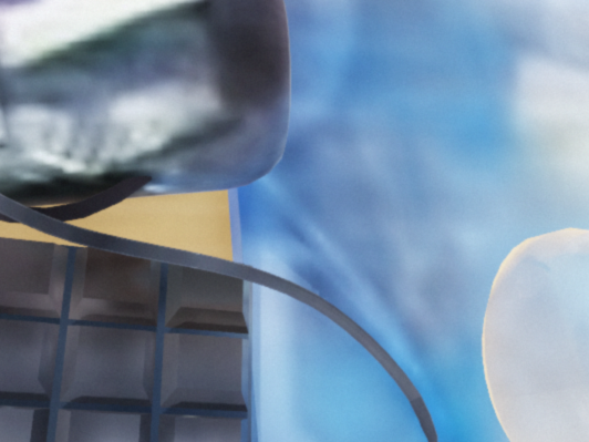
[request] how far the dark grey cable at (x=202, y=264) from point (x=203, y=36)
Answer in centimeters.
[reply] 4.7 centimeters
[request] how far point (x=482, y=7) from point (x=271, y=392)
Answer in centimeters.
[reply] 15.0 centimeters
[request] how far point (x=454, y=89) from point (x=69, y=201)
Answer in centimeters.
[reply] 12.3 centimeters
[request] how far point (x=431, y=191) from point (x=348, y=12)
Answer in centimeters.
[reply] 6.4 centimeters
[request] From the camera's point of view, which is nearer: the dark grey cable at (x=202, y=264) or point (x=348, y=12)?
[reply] the dark grey cable at (x=202, y=264)
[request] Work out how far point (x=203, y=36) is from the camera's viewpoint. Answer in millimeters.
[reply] 177 millimeters
